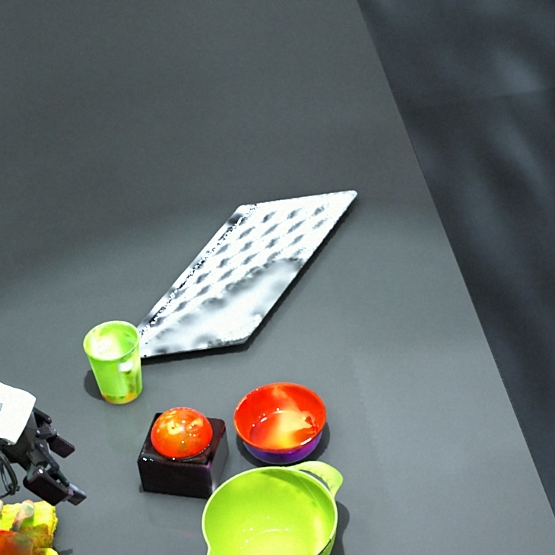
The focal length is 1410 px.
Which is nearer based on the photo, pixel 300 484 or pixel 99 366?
pixel 300 484

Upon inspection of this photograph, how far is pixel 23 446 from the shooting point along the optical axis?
1764 mm

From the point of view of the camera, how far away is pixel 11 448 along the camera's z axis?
5.757 feet

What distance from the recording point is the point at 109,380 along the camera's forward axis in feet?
7.304

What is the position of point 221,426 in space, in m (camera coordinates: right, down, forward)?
(-0.084, 0.224, 2.111)

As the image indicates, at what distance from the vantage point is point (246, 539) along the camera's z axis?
203.3 cm

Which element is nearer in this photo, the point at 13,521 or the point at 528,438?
the point at 13,521

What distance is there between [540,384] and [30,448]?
1.971 metres

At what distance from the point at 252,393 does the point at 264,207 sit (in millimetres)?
505

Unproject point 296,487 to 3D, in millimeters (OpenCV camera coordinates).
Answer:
(28, 302, 2029)

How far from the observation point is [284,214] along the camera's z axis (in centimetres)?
256.9

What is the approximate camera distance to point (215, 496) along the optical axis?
1992 millimetres

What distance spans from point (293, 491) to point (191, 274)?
21.96 inches

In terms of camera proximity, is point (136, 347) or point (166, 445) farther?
point (136, 347)

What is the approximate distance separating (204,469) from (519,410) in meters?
1.551

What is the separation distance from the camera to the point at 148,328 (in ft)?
7.746

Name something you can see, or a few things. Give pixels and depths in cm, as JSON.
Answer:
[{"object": "black box", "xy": [172, 462], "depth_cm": 206.0}, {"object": "green cup", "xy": [114, 339], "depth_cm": 227.3}, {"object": "green bowl", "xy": [253, 532], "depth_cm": 204.1}]

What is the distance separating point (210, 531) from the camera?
198.1cm
